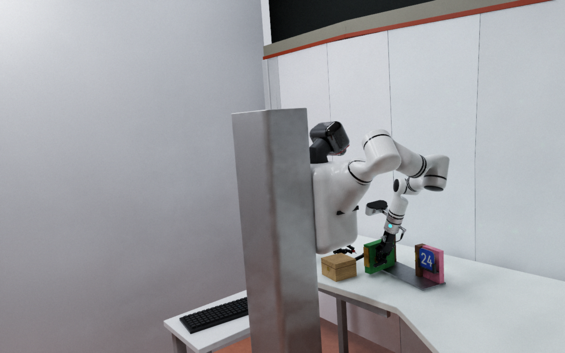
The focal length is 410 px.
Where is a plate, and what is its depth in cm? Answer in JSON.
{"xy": [425, 257], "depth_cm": 151.8}
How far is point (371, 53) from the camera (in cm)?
196.3
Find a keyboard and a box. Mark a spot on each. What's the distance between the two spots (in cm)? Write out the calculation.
Keyboard: at (238, 308), depth ~ 168.1 cm
Box: at (335, 263), depth ~ 160.1 cm
Difference in the image plane ~ 43.4 cm
Depth difference = 168.1 - 160.1 = 8.0 cm
Straight-line distance = sqrt(difference in the image plane**2 + depth difference**2) = sqrt(43.4**2 + 8.0**2) = 44.1 cm
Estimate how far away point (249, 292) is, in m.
1.240
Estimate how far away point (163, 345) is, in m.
2.345
